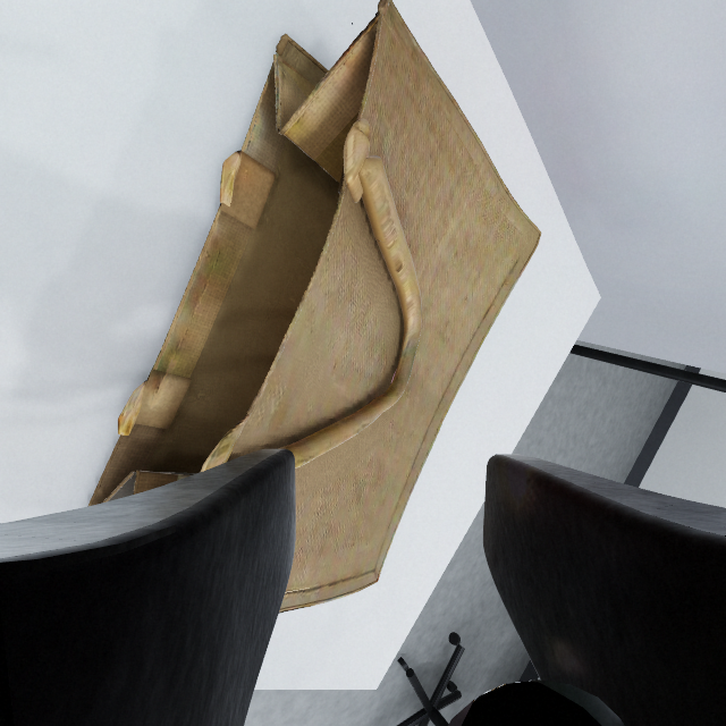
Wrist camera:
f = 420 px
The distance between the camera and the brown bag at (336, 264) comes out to 22.2 centimeters.
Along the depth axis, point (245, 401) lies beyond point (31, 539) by 31.0 centimeters.
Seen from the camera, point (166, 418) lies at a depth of 30.3 centimeters.
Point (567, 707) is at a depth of 1.5 centimeters.
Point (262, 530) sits 6.2 centimeters from the camera.
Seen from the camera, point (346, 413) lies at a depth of 29.9 centimeters.
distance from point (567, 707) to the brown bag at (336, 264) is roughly 21.8 centimeters
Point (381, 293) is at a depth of 28.5 centimeters.
